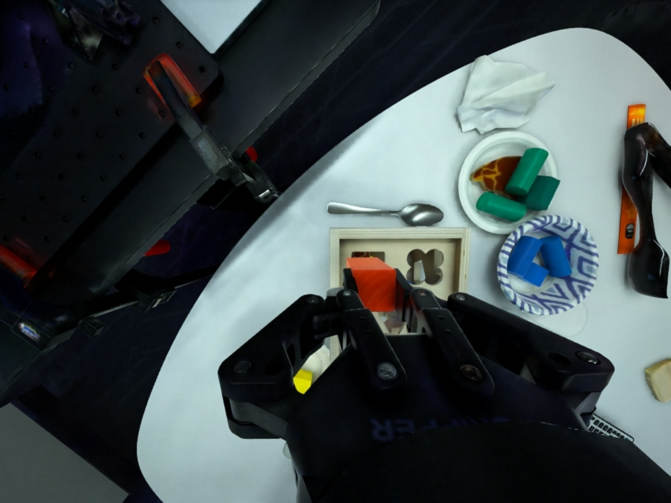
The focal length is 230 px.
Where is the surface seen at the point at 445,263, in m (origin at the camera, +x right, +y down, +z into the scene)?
(0.115, 0.013, 0.236)

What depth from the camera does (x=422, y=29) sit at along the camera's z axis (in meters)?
1.019

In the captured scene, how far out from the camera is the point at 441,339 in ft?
0.269

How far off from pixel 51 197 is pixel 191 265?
3.372ft

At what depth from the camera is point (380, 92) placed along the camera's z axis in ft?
3.421

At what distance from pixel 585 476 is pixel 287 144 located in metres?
1.186

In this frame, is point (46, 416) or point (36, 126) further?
point (46, 416)

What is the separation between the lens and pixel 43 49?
0.185m

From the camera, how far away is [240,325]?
373mm

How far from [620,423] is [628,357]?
12.8 cm

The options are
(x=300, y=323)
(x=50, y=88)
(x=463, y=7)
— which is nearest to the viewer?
(x=300, y=323)

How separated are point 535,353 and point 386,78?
4.191 ft

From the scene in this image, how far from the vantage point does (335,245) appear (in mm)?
219

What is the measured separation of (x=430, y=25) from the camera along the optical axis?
1017mm

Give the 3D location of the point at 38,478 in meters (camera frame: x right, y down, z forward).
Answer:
(-1.259, 0.962, 0.957)

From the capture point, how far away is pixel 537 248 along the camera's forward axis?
34.0 centimetres

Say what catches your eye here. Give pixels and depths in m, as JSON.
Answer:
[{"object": "orange strip", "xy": [624, 247], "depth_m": 0.370}, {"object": "crumpled tissue", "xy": [519, 87], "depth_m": 0.303}, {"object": "blue cylinder block", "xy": [524, 257], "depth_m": 0.341}]

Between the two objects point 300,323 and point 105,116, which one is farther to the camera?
point 105,116
